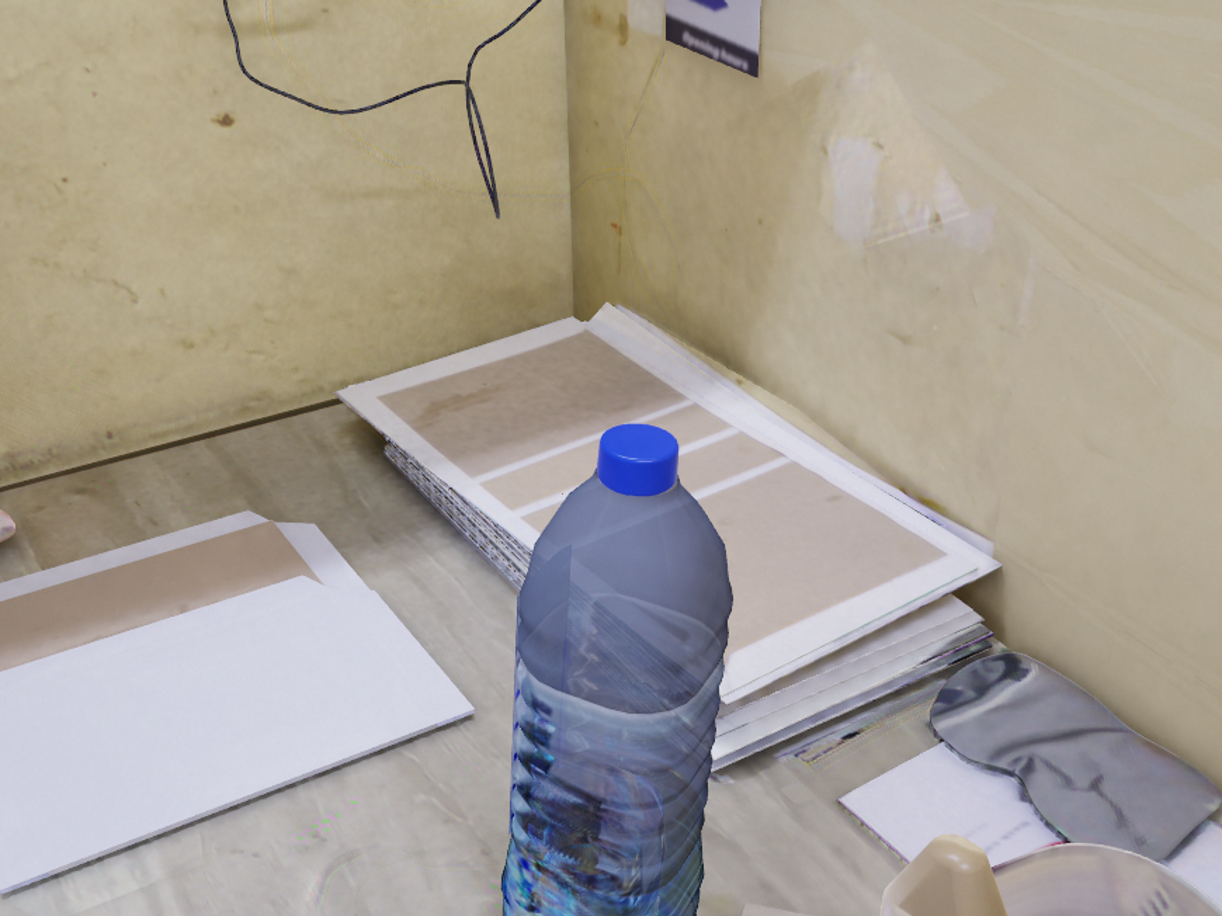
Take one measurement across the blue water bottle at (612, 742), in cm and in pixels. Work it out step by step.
True size ~ 8.3 cm
Edge pixels: (512, 732), (711, 753)
Size in pixels = sqrt((711 - 512)**2 + (753 - 732)**2) = 200 px
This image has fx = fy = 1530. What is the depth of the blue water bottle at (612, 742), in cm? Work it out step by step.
Distance from the camera = focal length * true size / size in pixels = 1530 * 8.3 / 200 = 63.5 cm
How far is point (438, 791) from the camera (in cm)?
81.2
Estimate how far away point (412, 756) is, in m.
0.835
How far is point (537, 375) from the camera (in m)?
1.088
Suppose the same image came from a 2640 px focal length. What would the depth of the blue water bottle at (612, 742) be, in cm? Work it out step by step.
Distance from the camera = focal length * true size / size in pixels = 2640 * 8.3 / 200 = 109.6 cm
